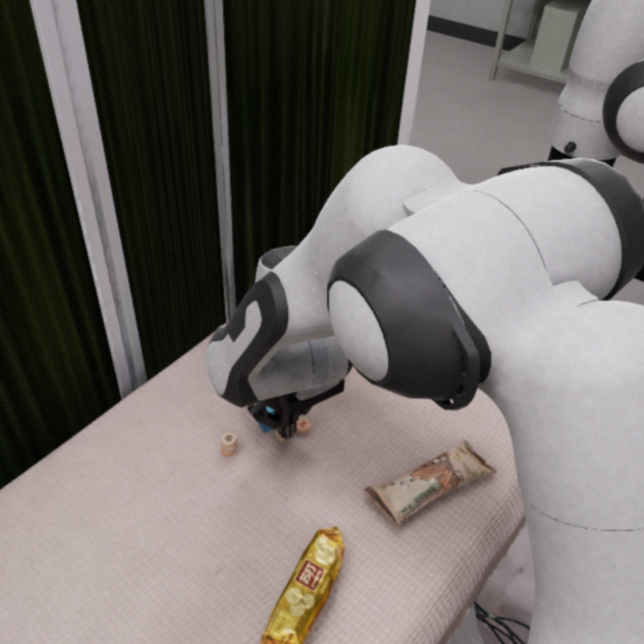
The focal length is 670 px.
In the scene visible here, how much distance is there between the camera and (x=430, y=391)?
1.309 ft

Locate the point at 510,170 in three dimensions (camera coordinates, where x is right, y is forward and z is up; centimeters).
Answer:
(13.3, 49.2, 10.7)

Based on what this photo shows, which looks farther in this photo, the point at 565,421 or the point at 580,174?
the point at 580,174

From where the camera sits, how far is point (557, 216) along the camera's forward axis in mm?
410

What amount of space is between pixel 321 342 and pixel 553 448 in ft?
1.39

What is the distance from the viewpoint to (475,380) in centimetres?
38.1

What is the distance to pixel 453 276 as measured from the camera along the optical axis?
1.259 feet

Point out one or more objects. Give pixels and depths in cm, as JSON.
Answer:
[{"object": "golden snack packet", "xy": [286, 638], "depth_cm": 78.4}, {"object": "beige-brown snack packet", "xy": [441, 470], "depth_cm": 100.5}]

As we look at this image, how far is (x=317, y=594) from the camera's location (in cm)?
82.8

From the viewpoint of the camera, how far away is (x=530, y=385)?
0.38 meters

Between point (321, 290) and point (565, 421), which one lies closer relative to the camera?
point (565, 421)

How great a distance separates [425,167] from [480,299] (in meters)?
0.14

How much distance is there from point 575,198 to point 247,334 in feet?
1.14

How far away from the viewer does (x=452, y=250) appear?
38.9 centimetres

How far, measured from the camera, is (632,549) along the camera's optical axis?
1.212ft

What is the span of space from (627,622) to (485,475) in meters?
0.64

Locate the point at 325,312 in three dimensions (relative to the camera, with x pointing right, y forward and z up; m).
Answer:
(0.003, 0.584, 0.008)
